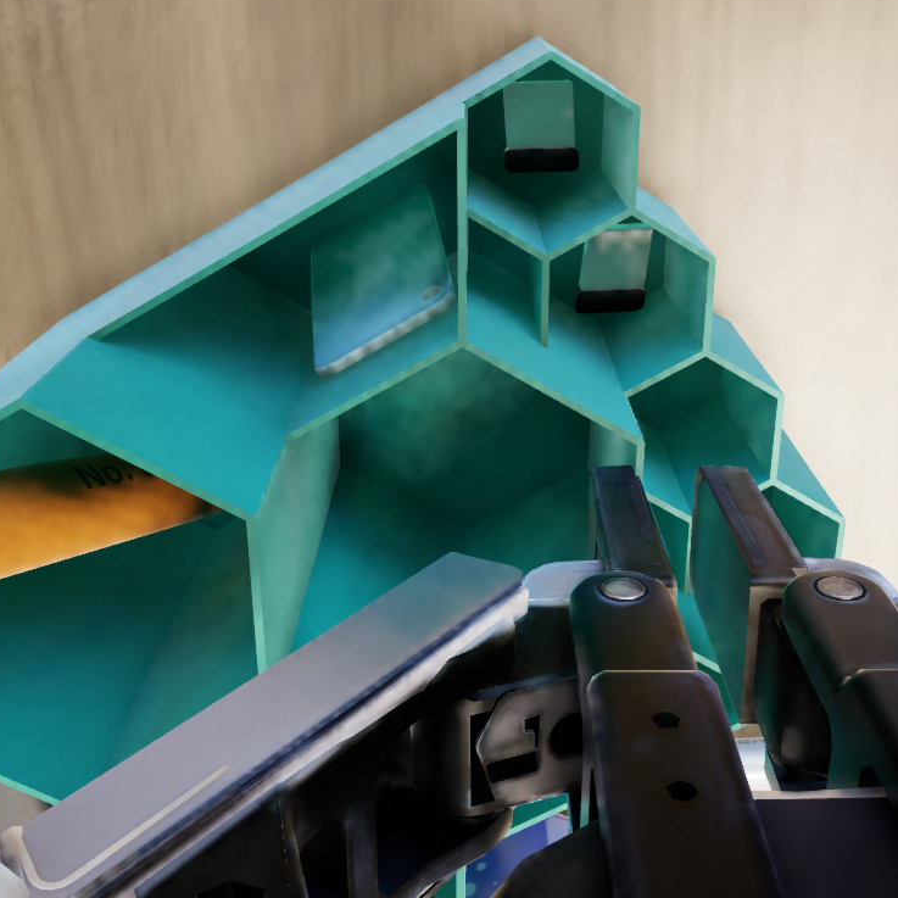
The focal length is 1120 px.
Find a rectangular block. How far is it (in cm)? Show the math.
Location: (353, 267)
Edges: (311, 316), (442, 241)
Span in the image = √((442 − 311)² + (316 − 241)²) = 151 px
Physical span ≈ 2.5 cm
Depth = focal length × physical span ÷ span in the image = 1120 × 2.5 ÷ 151 = 18.5 cm
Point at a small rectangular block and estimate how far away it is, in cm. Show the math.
Location: (548, 132)
Edges: (538, 80), (541, 171)
Span in the image = √((541 − 538)² + (171 − 80)²) = 91 px
Physical span ≈ 1.5 cm
Depth = focal length × physical span ÷ span in the image = 1120 × 1.5 ÷ 91 = 18.5 cm
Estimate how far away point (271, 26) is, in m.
0.196
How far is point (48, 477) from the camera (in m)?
0.154
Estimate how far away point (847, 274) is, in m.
0.215
